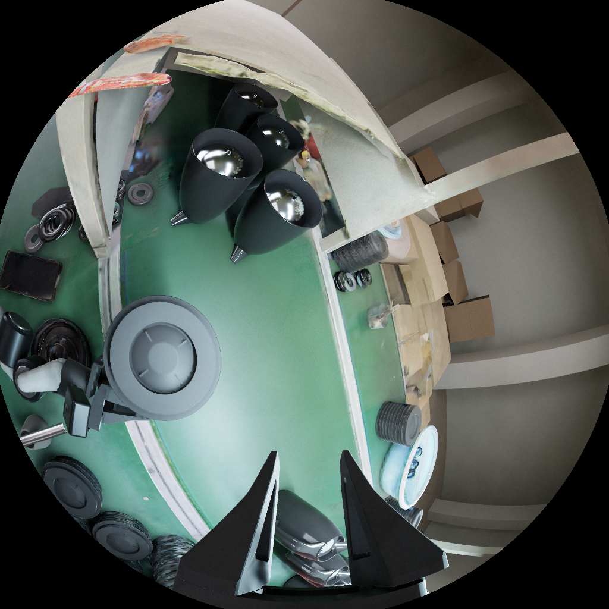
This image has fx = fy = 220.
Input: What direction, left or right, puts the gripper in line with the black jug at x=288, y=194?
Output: left
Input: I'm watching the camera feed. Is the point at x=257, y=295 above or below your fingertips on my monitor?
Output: above
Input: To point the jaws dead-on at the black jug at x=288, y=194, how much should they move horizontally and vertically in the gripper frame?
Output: left: 30 mm, then up: 172 mm
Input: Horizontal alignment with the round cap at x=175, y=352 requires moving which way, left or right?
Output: left
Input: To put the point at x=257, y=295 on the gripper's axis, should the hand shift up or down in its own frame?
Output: down
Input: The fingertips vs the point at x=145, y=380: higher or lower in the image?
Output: lower
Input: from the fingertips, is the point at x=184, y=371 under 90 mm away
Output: no
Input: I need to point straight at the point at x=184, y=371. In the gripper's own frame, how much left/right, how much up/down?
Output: left: 122 mm, then down: 17 mm
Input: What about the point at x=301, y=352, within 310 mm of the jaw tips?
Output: no
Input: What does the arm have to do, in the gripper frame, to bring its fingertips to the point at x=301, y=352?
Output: left: 11 mm, then down: 179 mm, then forward: 390 mm
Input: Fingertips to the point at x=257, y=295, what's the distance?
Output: 411 mm
